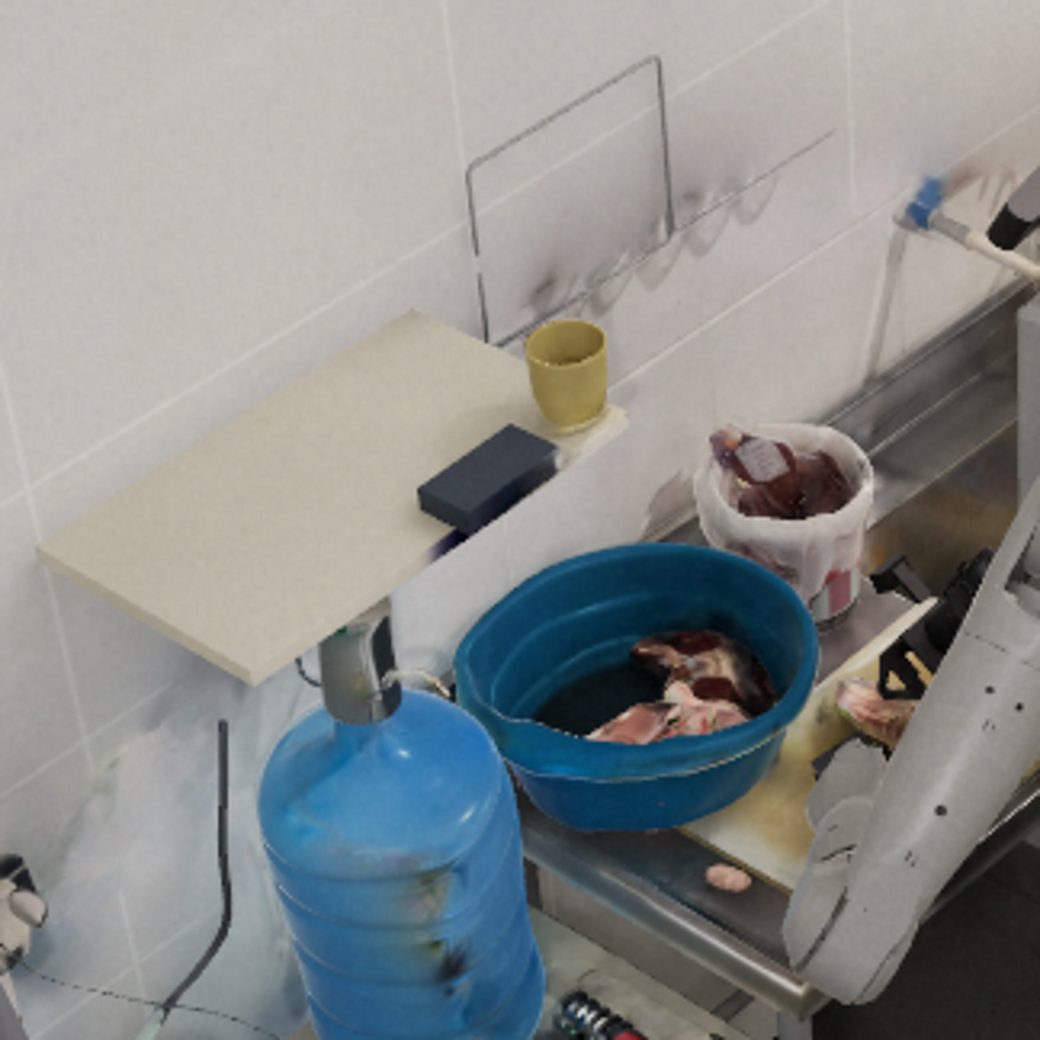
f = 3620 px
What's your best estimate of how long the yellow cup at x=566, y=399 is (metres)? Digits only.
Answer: 0.11
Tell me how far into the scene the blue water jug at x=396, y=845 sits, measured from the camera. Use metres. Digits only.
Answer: 3.65
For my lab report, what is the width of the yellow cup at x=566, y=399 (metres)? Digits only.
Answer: 0.08
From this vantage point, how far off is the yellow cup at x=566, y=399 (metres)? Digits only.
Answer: 3.57
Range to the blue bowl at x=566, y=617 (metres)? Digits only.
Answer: 4.16
